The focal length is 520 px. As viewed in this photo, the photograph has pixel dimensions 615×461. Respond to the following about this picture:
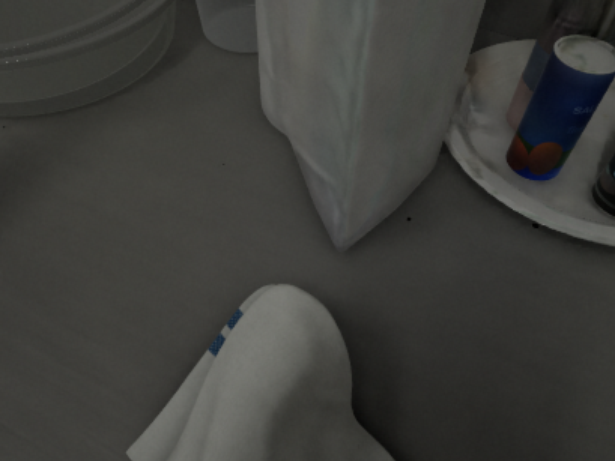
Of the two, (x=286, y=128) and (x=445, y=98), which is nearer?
(x=445, y=98)

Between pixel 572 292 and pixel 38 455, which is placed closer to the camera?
pixel 38 455

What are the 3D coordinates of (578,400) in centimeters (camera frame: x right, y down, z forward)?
(14.4, 9.0, 27.0)

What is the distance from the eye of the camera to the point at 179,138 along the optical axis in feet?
1.276

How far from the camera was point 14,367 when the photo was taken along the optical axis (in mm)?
275

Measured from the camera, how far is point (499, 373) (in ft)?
0.914

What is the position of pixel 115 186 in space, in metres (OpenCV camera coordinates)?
(-0.132, -0.030, 0.357)

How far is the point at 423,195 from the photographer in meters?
0.359

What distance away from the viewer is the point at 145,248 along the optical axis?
325 millimetres

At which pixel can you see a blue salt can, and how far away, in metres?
[582,71], 0.298 metres

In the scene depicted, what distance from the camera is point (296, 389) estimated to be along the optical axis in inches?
8.51

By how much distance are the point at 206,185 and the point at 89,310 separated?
11.4 cm

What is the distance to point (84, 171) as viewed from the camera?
14.38 inches

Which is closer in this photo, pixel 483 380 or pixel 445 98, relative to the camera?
pixel 483 380

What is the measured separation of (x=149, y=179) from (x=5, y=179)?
3.85 inches

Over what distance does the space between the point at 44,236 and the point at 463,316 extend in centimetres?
26.4

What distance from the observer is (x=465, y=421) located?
10.31 inches

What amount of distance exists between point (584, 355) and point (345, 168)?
170 mm
